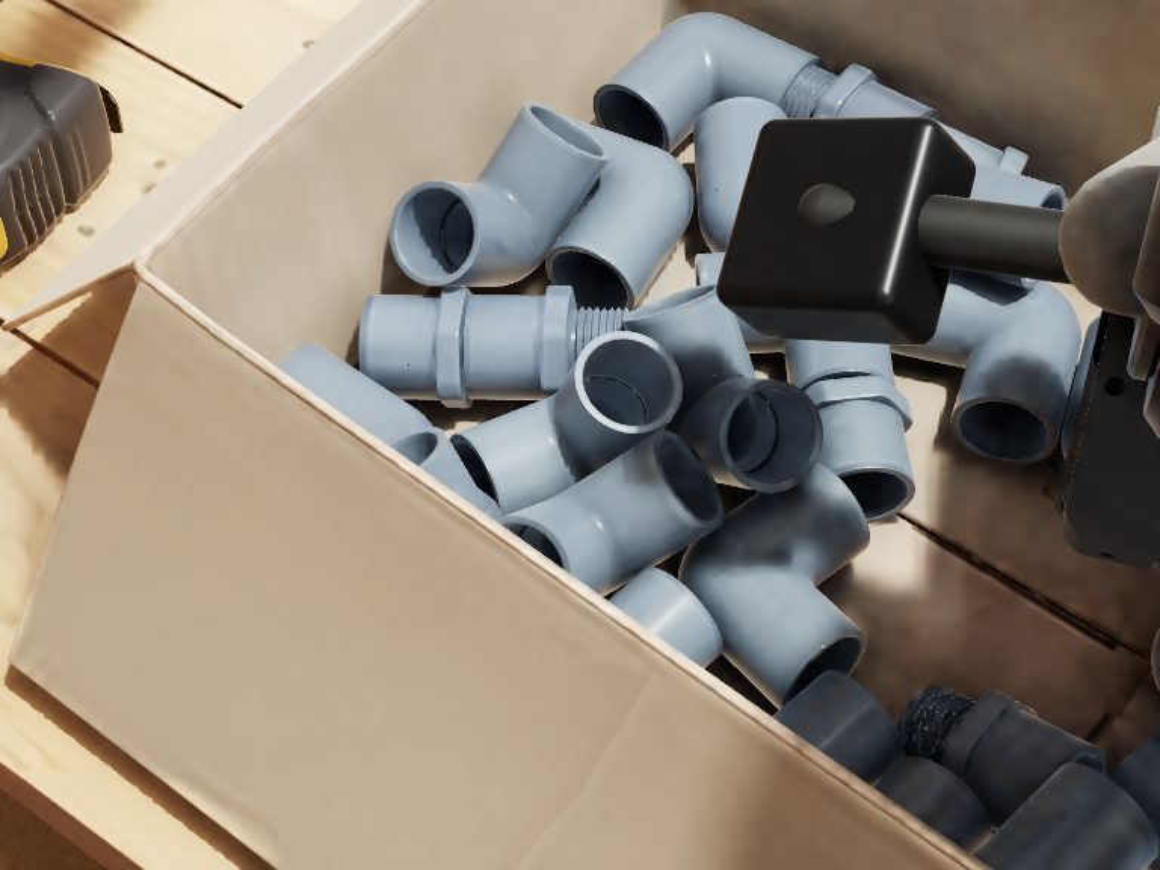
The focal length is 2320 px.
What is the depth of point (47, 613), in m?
0.53
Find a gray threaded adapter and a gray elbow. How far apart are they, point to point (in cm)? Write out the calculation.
Gray threaded adapter: at (417, 351), depth ≈ 56.6 cm
Gray elbow: at (521, 233), depth ≈ 58.1 cm
Gap across the image ≈ 3.9 cm
Depth gap = 58.1 − 56.6 = 1.5 cm
Distance = √(gap across the image² + depth gap²) = √(3.9² + 1.5²) = 4.2 cm
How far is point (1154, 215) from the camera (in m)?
0.30
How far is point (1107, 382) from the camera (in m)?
0.45
